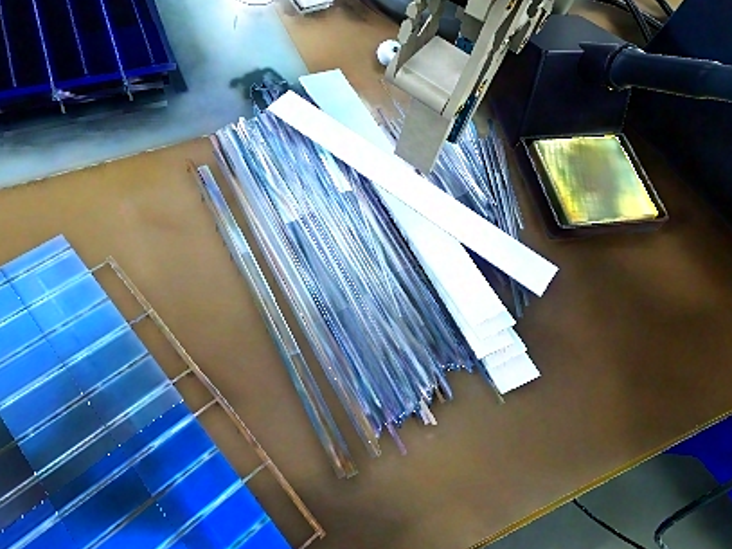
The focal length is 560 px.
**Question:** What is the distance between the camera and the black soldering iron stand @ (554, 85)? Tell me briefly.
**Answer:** The camera is 340 millimetres from the black soldering iron stand @ (554, 85).

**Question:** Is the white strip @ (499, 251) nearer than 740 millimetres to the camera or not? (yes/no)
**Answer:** Yes.

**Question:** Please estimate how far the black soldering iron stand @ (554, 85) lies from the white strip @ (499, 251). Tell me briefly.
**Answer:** Roughly 111 millimetres.

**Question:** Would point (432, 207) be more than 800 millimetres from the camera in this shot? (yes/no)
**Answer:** No.

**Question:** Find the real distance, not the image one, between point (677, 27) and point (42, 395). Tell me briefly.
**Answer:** I'd say 393 millimetres.

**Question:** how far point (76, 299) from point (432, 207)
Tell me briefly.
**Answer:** Approximately 189 millimetres.

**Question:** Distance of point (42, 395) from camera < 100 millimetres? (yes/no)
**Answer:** No.

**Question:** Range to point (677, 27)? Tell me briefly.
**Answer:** Approximately 343 millimetres.

